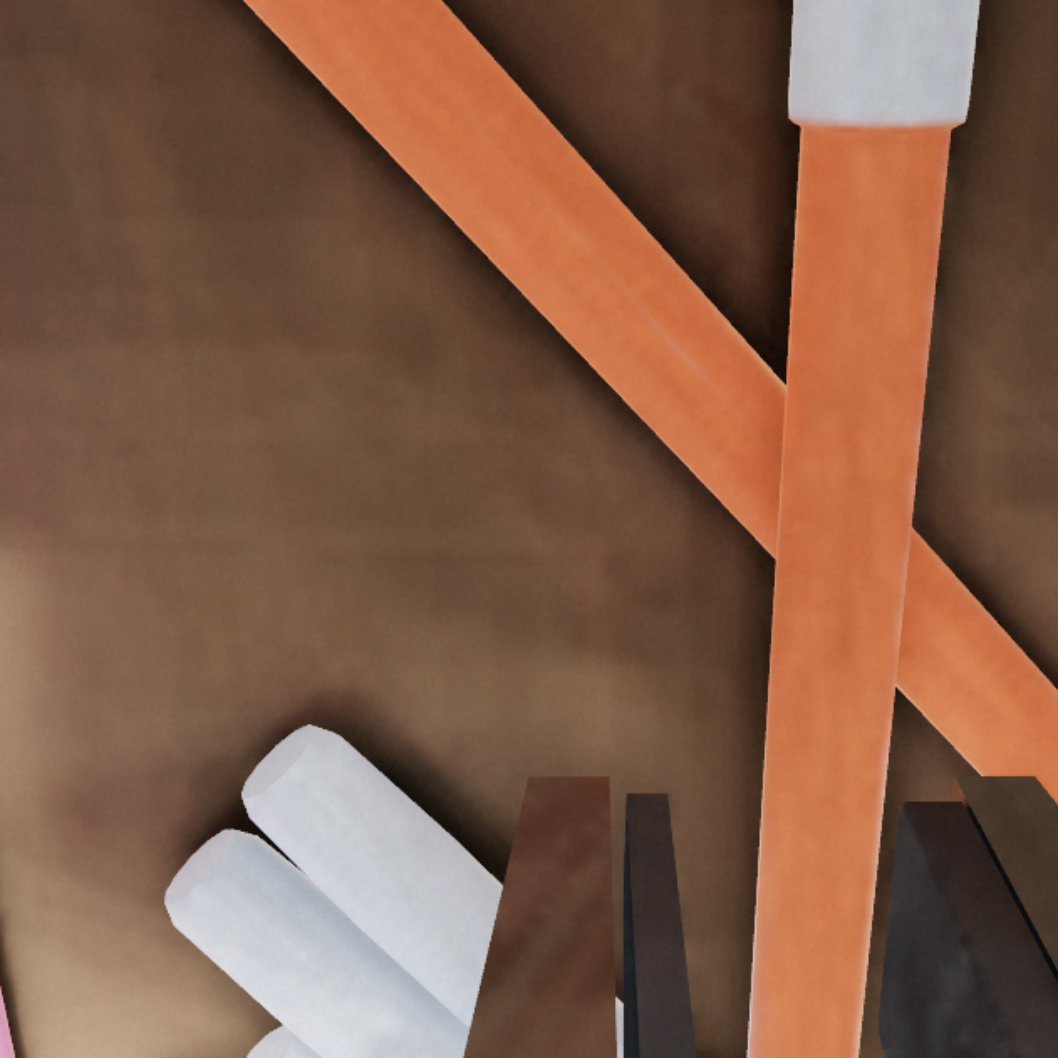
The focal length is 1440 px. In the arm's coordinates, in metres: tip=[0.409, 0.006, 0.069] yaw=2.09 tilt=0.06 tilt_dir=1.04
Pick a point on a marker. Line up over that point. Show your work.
Marker: pixel (300, 785)
Going straight down, the gripper lands at: (706, 645)
Offset right in the image ~ -0.029 m
Offset up in the image ~ -0.006 m
Image right, in the arm's axes = (cos(yaw), sin(yaw)) = (cos(2.09), sin(2.09)) = (-0.496, 0.868)
Image up, in the arm's axes = (-sin(yaw), cos(yaw)) = (-0.868, -0.496)
Move = offset right * image right + offset up * image up = -0.029 * (-0.496, 0.868) + (-0.006) * (-0.868, -0.496) = (0.020, -0.022) m
New position = tip + move = (0.409, 0.006) + (0.020, -0.022) = (0.429, -0.016) m
Distance to move = sqrt(0.020**2 + (-0.022)**2) = 0.030 m
Lined up already (within 0.02 m)? 0.030 >= 0.02, so no
